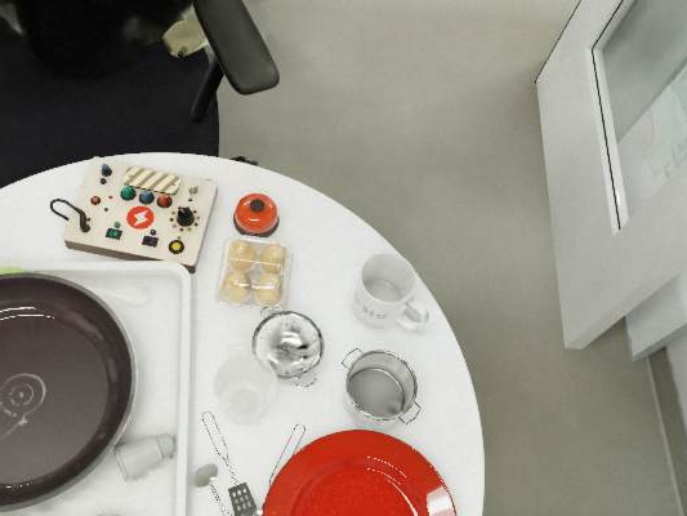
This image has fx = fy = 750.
Query: Does point (x=433, y=262) appear deeper in the image than the steel pot near (x=382, y=388)?
Result: yes
Query: Does the grey cylinder near (x=150, y=448) appear deeper in the image than point (x=652, y=200)?
Result: no
Query: please estimate depth for the mug near (x=382, y=281)
[m]
Result: The camera is 1.138 m from the mug near (x=382, y=281).
Query: what is distance of the clear container near (x=245, y=391) to the camera
[m]
Result: It's roughly 1.039 m from the lens.
Query: how far away is the wooden busy board near (x=116, y=205) from the camera in this shot
[m]
Result: It's 1.112 m away.
Query: The steel colander near (x=309, y=350) and point (x=505, y=391): which of them is farther from the lens?
Result: Probably point (x=505, y=391).
